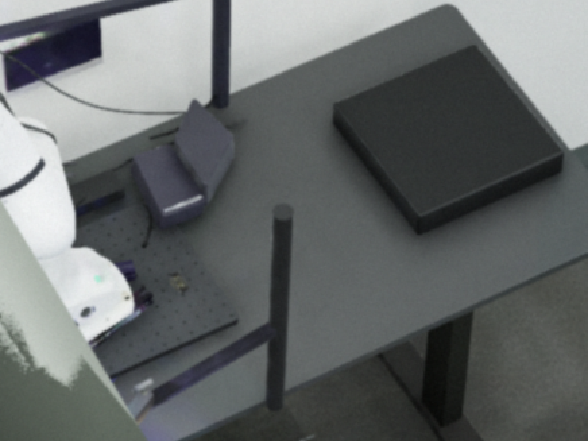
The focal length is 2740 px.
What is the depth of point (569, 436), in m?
5.650
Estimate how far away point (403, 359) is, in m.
5.633
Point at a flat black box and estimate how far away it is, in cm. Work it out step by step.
Pixel: (420, 120)
Edges: (369, 172), (524, 103)
Span in the image = √((524 - 369)² + (172 - 103)²) = 170 px
True span ≈ 30.7 cm
Depth = focal length · true span / span in the image = 2740 · 30.7 / 170 = 494.8 cm
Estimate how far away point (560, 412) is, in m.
5.686
